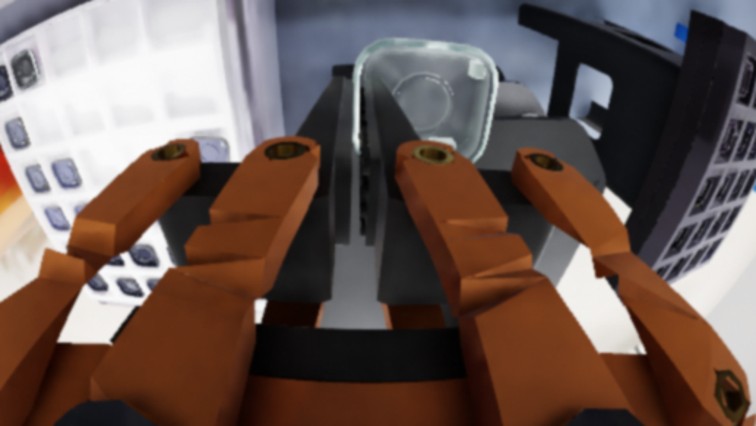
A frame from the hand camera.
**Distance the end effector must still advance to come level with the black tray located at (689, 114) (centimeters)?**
15.0

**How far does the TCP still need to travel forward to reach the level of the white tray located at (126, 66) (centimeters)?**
17.2

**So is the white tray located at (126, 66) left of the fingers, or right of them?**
left

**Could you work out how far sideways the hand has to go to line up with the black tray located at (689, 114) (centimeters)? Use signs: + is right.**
41.8

